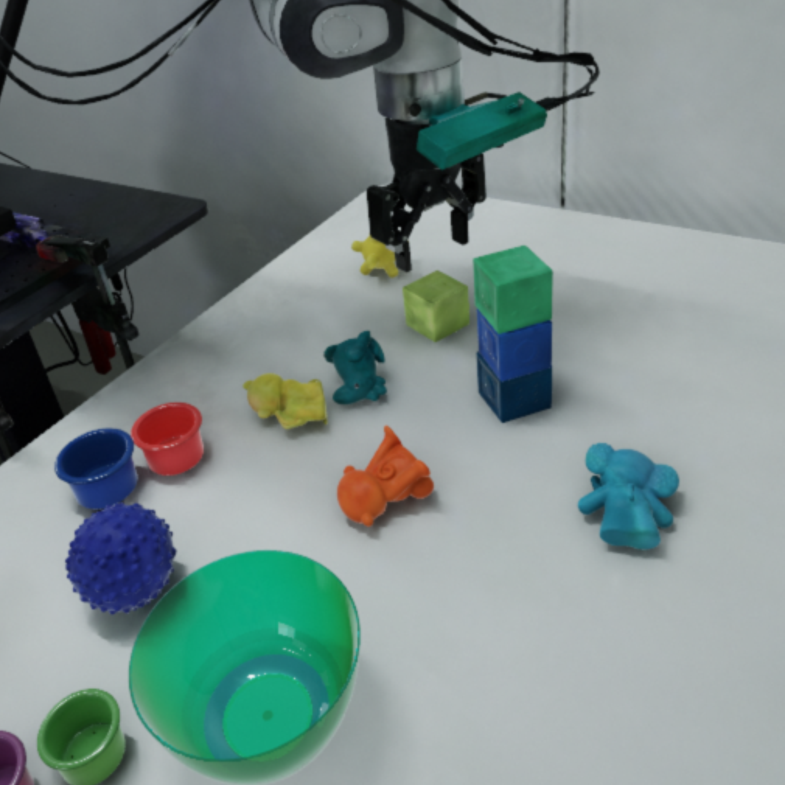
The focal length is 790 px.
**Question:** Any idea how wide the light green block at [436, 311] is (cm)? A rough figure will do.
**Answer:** 8 cm

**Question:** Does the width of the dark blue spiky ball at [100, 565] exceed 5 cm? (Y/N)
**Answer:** Y

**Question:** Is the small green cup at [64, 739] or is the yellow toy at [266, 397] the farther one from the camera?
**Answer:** the yellow toy

